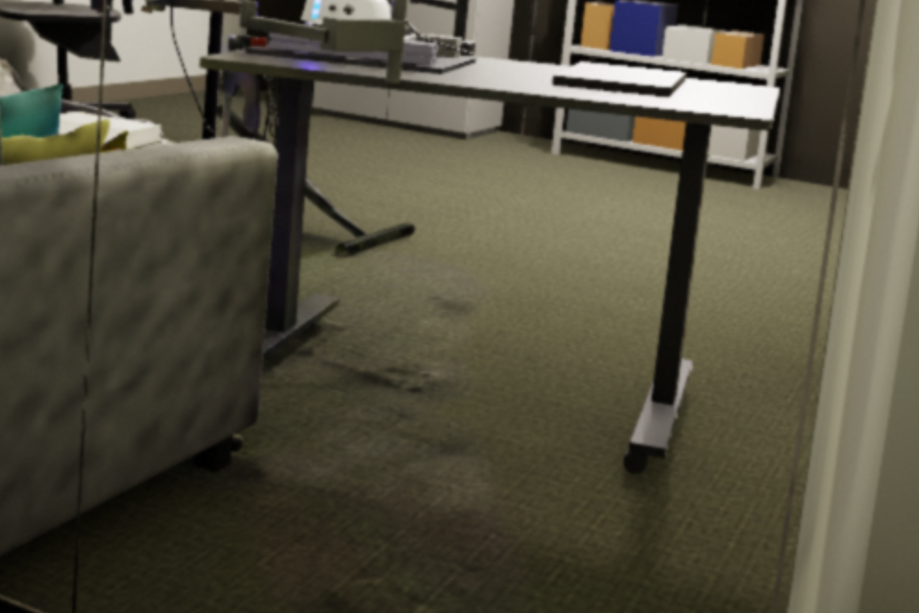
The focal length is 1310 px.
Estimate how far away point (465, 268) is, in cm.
414.7
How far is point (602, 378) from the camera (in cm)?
323.7
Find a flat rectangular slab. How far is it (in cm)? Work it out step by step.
Position in the image: (647, 82)
Endpoints: (557, 73), (681, 85)
Size in the image = √((681 − 557)² + (85 − 73)²) = 125 px
True size ≈ 26.7 cm
Distance from the camera = focal length × true size ÷ size in the image = 1310 × 26.7 ÷ 125 = 279.8 cm
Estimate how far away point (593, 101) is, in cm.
257.5
